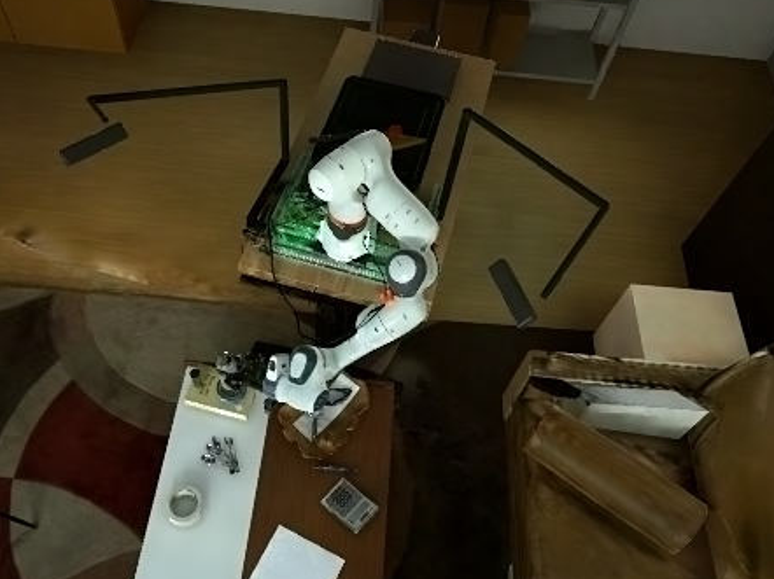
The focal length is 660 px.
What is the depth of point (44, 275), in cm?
286.7
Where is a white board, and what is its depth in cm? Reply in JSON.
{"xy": [205, 574], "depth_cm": 187.0}
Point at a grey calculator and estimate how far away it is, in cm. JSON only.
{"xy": [361, 509], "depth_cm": 195.8}
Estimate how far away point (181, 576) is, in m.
1.865
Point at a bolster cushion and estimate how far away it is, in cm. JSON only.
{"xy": [612, 481], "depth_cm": 186.1}
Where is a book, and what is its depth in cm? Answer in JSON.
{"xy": [209, 397], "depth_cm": 211.1}
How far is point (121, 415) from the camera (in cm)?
253.3
